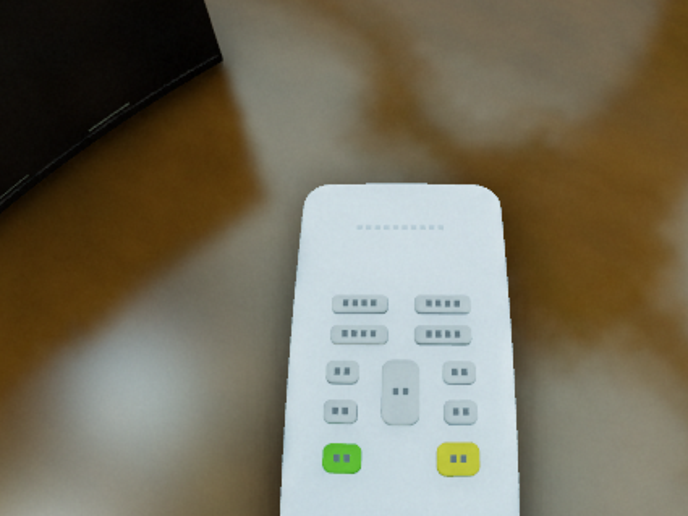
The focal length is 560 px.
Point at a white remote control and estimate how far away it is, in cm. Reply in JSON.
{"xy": [371, 416], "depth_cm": 13.0}
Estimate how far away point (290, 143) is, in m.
0.18
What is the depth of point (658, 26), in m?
0.20
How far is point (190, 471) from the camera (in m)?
0.14
